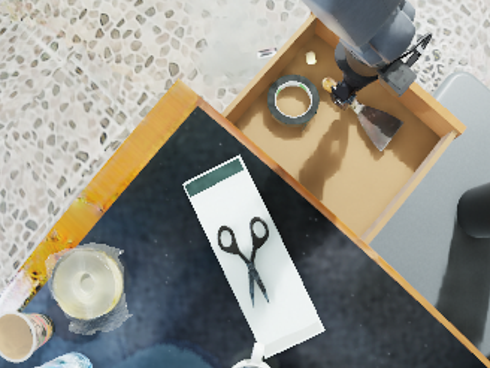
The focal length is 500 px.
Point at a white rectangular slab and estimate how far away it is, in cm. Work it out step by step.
Location: (287, 308)
Opposite edges: (211, 169), (295, 345)
Apparent size = √((295 − 211)² + (345 − 169)²) = 195 px
Actual size ≈ 29.7 cm
Distance = focal length × actual size ÷ apparent size = 500 × 29.7 ÷ 195 = 76.2 cm
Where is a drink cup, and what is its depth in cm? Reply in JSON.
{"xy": [12, 326], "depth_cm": 70.0}
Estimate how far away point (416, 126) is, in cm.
87.7
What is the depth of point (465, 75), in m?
1.178
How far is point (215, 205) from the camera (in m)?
0.762
